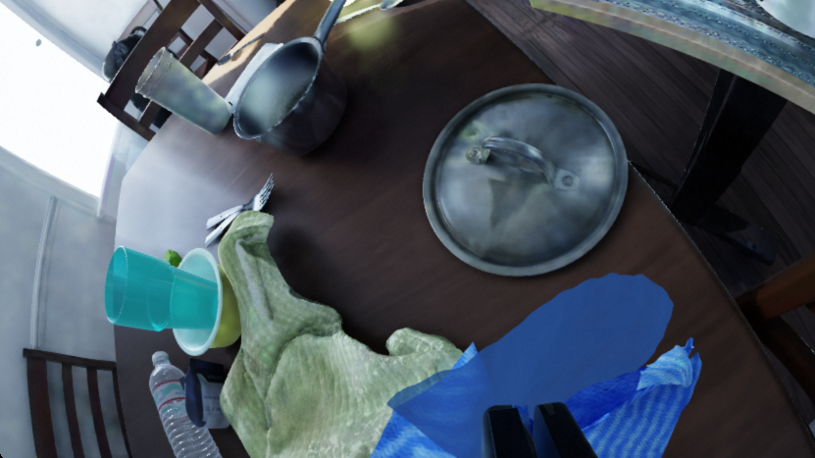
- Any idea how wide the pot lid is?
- 19.1 centimeters
